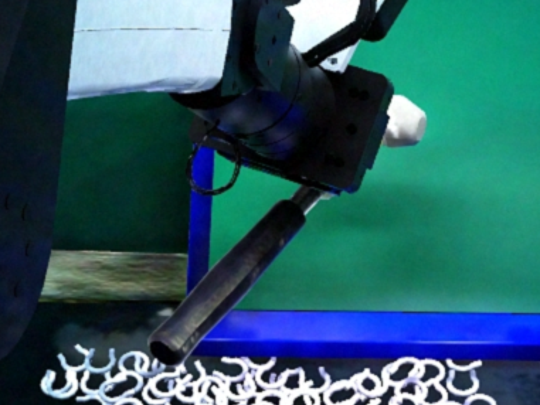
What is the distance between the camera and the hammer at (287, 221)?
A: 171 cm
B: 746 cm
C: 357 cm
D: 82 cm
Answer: D: 82 cm
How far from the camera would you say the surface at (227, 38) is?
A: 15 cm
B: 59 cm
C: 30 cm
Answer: B: 59 cm
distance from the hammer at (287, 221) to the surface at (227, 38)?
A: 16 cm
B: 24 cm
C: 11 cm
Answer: B: 24 cm
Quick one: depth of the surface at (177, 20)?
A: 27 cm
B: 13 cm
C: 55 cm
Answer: C: 55 cm
